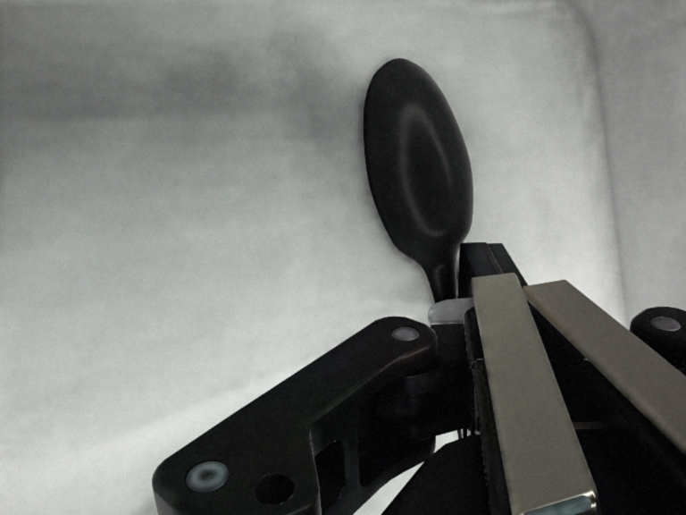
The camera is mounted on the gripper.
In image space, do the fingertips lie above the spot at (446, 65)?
No.
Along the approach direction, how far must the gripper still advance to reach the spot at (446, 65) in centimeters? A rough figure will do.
Something like 3 cm.
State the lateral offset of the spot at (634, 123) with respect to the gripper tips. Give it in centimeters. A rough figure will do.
Close to 6 cm to the right.
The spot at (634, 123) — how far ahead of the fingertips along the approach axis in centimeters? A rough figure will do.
6 cm ahead.
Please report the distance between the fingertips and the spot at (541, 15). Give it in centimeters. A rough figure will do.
Something like 9 cm.
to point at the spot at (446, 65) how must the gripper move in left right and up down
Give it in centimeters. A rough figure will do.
It needs 1 cm to the left and 5 cm up.
